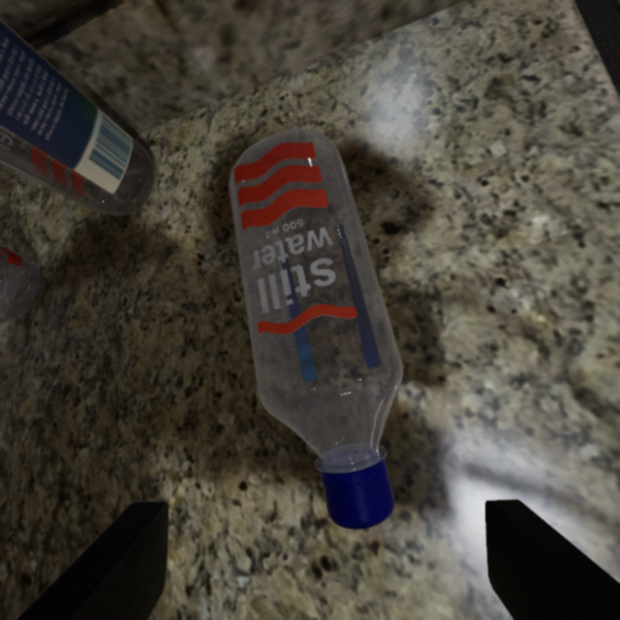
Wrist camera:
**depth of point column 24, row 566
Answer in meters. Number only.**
0.188

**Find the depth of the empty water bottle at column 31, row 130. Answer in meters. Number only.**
0.148

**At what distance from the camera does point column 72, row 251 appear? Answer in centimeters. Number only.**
24.0

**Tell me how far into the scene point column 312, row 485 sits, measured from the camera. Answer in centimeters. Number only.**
14.6

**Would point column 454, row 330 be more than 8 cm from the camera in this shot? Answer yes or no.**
yes

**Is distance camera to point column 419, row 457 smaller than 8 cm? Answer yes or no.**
no

